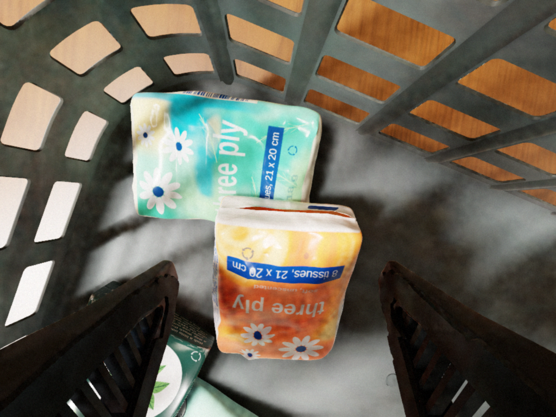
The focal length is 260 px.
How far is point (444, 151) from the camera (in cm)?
11.2
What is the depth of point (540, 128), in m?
0.076
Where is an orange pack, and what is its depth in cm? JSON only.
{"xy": [265, 289], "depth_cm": 9.4}
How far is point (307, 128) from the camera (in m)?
0.100
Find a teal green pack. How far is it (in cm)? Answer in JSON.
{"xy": [246, 149], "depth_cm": 10.0}
